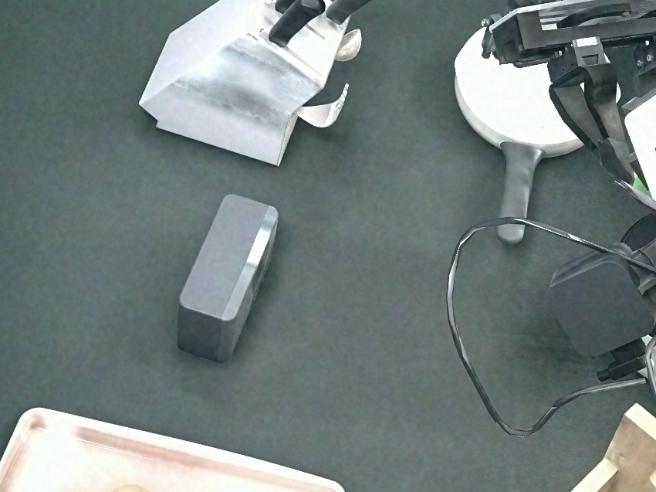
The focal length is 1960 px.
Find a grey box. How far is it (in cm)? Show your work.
Pixel: (224, 271)
Opposite edges: (193, 354), (256, 200)
Apparent size = sqrt((256 - 193)^2 + (354 - 200)^2) = 166 px
Physical size ≈ 11.2 cm
Distance from the camera = focal length * physical size / apparent size = 1960 * 11.2 / 166 = 132.2 cm
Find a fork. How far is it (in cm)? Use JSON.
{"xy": [318, 116], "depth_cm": 135.1}
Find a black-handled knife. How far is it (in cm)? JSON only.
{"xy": [286, 25], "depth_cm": 128.5}
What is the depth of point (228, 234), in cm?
130.6
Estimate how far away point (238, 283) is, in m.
1.285
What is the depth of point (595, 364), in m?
1.347
